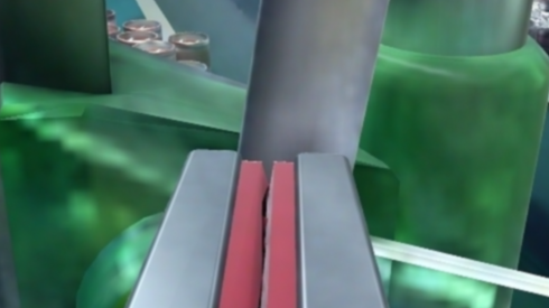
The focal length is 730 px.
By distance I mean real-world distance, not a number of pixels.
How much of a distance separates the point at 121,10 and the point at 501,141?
1306 millimetres

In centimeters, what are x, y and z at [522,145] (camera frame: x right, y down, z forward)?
(6.1, -0.2, 18.1)

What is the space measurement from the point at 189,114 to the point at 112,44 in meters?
0.048

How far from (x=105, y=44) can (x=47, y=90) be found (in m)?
0.015

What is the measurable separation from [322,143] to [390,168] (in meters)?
0.094

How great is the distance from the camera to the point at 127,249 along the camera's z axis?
14.6 centimetres

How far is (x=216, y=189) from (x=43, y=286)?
0.331 ft

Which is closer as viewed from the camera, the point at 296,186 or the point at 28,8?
the point at 296,186

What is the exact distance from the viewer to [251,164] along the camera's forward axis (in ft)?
0.234

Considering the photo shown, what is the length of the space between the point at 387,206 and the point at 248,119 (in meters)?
0.094

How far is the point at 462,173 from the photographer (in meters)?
0.178

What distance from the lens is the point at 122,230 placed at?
152 mm

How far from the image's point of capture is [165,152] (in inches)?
5.91

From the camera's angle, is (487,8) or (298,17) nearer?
(298,17)

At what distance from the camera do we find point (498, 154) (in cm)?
17.7

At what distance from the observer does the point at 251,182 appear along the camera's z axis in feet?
0.221

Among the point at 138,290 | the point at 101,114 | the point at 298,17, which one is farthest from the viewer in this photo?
the point at 101,114

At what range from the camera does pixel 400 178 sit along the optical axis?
182 millimetres

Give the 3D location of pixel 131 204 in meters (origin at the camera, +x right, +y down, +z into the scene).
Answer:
(-0.030, 0.011, 0.151)

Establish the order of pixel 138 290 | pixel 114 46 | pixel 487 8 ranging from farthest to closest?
pixel 114 46 > pixel 487 8 > pixel 138 290

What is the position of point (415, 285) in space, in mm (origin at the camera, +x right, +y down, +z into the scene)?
(37, 34, 192)

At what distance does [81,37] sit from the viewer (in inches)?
5.90

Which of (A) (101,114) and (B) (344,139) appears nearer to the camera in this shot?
(B) (344,139)
